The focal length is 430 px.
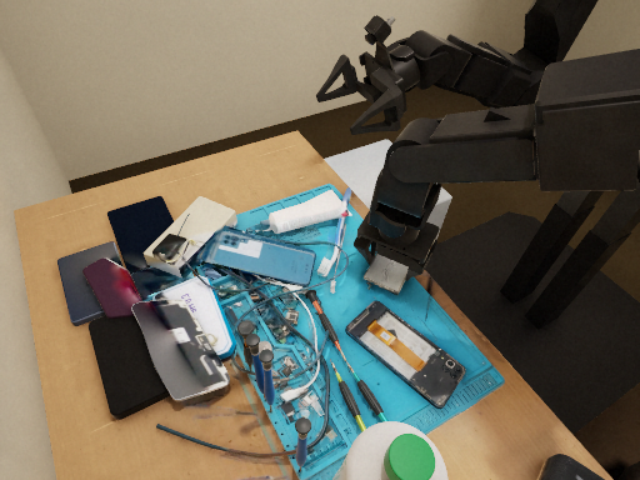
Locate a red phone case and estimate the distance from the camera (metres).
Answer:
[120,300], 0.603 metres

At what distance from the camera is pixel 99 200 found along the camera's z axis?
0.768 metres

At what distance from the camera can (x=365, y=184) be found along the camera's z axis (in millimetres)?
1248

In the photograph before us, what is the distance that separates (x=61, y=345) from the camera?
0.579m

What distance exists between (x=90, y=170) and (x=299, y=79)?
103.9 centimetres

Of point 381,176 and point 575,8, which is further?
point 575,8

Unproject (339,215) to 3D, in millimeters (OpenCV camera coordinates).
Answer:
(33, -42, 740)

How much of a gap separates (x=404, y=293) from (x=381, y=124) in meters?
0.262

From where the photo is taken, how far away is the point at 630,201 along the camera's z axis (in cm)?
84.5

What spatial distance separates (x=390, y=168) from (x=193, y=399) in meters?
0.374

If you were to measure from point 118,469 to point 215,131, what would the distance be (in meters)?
1.763

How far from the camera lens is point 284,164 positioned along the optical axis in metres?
0.863

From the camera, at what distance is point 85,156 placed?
1804mm

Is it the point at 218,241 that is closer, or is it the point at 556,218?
the point at 218,241

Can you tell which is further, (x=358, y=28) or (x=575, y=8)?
(x=358, y=28)

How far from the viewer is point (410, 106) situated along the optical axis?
2381 mm

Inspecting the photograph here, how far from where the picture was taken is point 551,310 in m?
1.109

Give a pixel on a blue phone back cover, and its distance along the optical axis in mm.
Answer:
(286, 263), 670 mm

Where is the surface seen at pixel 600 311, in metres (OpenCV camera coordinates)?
(0.799, 0.205, 1.223)
